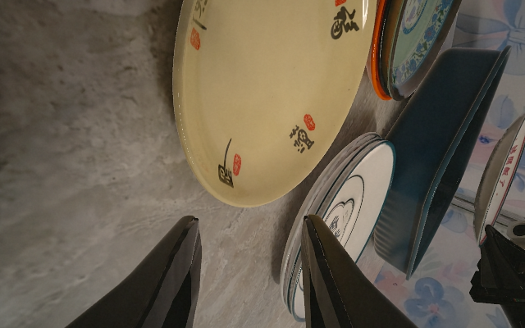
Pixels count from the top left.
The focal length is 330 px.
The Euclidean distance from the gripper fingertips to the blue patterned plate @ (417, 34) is 0.271 m.
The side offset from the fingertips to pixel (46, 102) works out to 0.061 m to the left.
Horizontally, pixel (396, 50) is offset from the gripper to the right.
